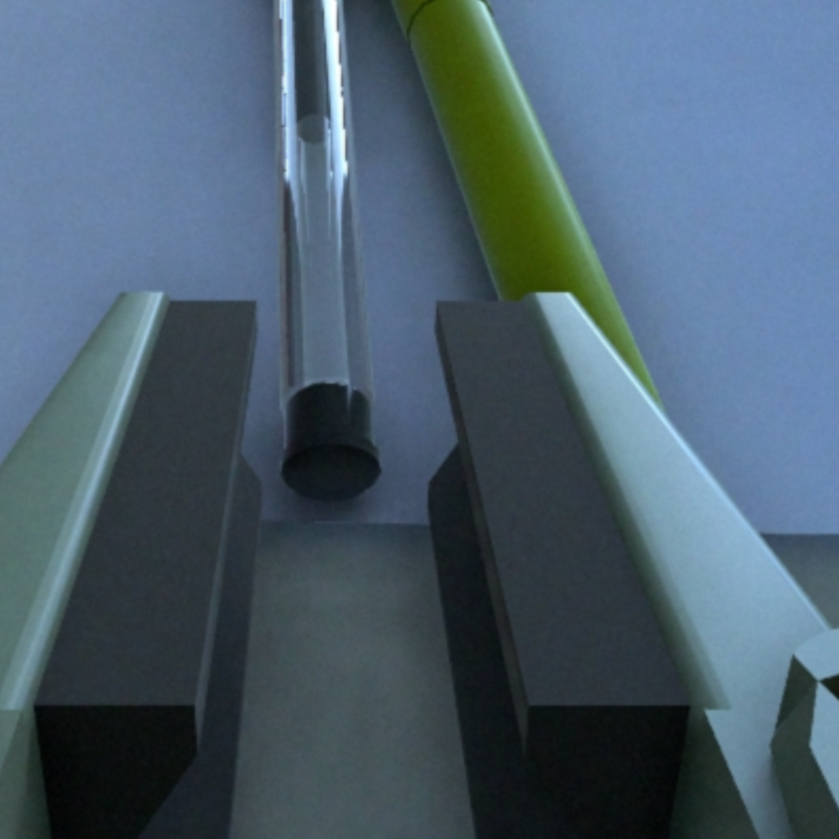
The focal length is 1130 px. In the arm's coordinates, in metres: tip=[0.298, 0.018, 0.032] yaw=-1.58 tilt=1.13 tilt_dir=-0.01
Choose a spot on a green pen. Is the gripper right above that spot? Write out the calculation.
Green pen: at (465, 54)
Going straight down, the gripper lands at: (343, 507)
Error right in the image ~ 0.015 m
Error up in the image ~ 0.060 m
Image right, in the arm's axes = (cos(yaw), sin(yaw)) = (cos(-1.58), sin(-1.58)) = (-0.009, -1.000)
Image up, in the arm's axes = (-sin(yaw), cos(yaw)) = (1.000, -0.009)
Move = error right * image right + error up * image up = 0.015 * (-0.009, -1.000) + 0.060 * (1.000, -0.009) = (0.060, -0.016) m
Target = tip + move = (0.298, 0.018) + (0.060, -0.016) = (0.358, 0.002) m
Distance to move = sqrt(0.060**2 + (-0.016)**2) = 0.062 m
Lined up (within 0.02 m)? 0.062 >= 0.02, so no
